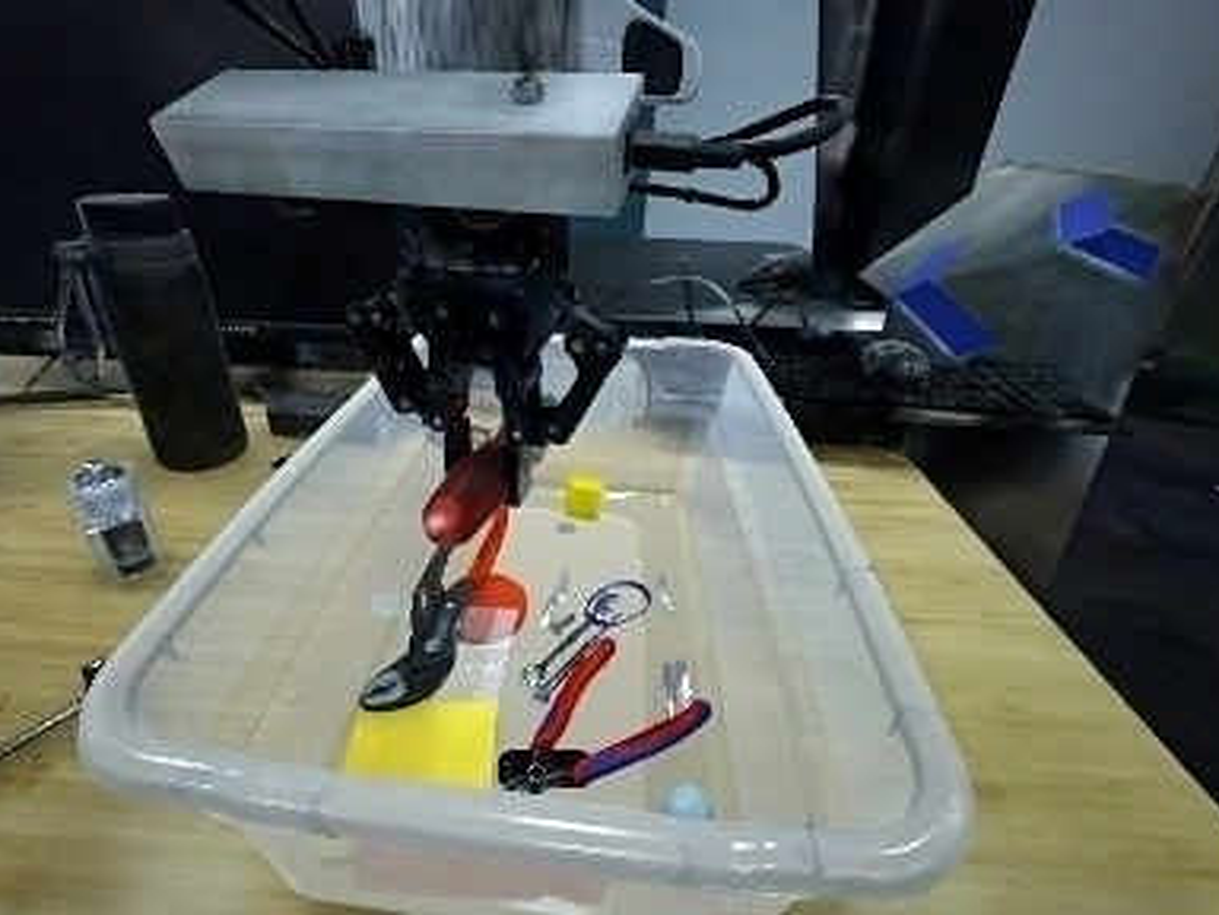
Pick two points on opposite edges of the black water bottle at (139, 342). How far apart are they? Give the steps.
True size ≈ 20.2 cm
Endpoints: (112, 241), (175, 473)
Apparent size = √((175 - 112)² + (473 - 241)²) = 240 px
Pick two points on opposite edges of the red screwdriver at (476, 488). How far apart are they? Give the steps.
True size ≈ 3.0 cm
Endpoints: (454, 469), (500, 508)
Apparent size = √((500 - 454)² + (508 - 469)²) = 60 px
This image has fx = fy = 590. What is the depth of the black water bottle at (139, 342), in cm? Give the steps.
Distance = focal length × true size / apparent size = 590 × 20.2 / 240 = 49.7 cm
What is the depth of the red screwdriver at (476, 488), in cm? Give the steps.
Distance = focal length × true size / apparent size = 590 × 3.0 / 60 = 29.5 cm
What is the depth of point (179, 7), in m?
0.570
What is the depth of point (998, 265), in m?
0.831
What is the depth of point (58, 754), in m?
0.313
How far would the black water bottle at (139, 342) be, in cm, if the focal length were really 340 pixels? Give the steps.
Distance = focal length × true size / apparent size = 340 × 20.2 / 240 = 28.6 cm
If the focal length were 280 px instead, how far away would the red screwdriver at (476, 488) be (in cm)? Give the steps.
Distance = focal length × true size / apparent size = 280 × 3.0 / 60 = 14.0 cm
